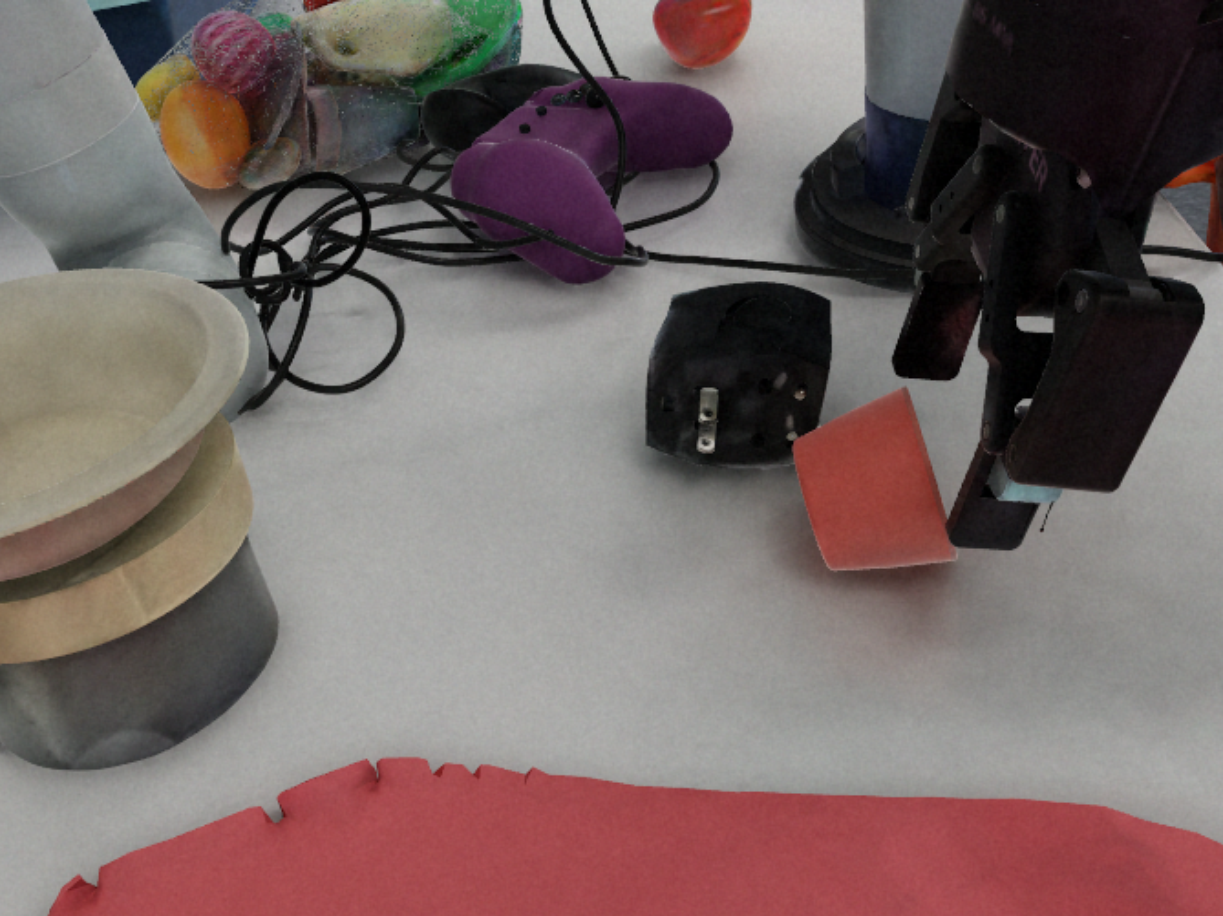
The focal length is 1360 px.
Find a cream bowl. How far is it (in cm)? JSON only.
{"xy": [105, 381], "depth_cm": 47.0}
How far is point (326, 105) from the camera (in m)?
0.762
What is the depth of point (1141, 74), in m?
0.306
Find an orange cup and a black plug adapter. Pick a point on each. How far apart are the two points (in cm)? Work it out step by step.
Orange cup: at (891, 518), depth ≈ 41.9 cm
Black plug adapter: at (721, 340), depth ≈ 48.1 cm
Difference in the image plane ≈ 7.8 cm
Depth difference = 48.1 − 41.9 = 6.2 cm
Distance = √(difference in the image plane² + depth difference²) = √(7.8² + 6.2²) = 10.0 cm
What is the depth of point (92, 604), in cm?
39.7
